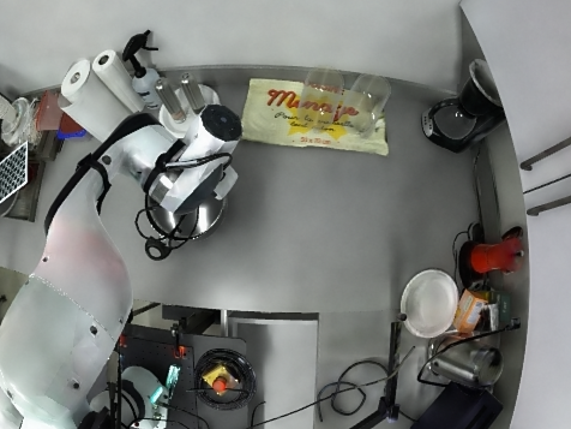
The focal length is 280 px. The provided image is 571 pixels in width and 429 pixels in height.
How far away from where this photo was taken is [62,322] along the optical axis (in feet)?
0.52

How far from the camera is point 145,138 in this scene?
0.34 meters

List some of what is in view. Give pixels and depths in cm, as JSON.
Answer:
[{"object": "paper towel roll", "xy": [91, 107], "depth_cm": 66.2}, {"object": "coffee equipment", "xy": [456, 114], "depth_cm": 77.8}, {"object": "steel kettle", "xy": [474, 359], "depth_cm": 55.5}]

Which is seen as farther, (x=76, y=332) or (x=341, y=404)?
(x=341, y=404)

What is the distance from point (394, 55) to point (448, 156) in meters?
0.44

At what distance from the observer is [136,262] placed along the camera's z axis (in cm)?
80.3

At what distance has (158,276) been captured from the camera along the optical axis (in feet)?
2.62

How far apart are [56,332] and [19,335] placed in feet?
0.12

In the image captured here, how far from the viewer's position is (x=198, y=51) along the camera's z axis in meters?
0.76

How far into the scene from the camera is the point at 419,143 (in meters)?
0.92

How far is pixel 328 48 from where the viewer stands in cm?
74.6

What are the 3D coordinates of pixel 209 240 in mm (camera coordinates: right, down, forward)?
(-234, 82, 826)

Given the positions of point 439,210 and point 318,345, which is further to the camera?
point 439,210

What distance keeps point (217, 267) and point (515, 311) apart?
984 mm

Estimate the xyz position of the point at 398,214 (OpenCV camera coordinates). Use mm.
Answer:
(376, 2, 864)

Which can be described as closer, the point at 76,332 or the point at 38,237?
the point at 76,332

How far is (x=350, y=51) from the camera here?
0.75 meters

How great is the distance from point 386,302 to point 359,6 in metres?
0.87
